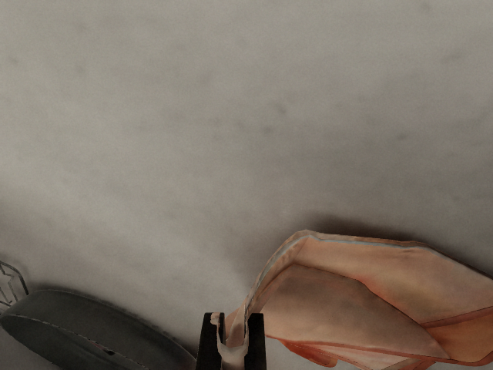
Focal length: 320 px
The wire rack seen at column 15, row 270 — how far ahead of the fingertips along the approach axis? Roughly 0.152 metres
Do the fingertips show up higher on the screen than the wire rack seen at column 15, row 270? No
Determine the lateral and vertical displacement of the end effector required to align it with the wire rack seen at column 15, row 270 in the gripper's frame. Left by 0.215 metres and down by 0.117 metres
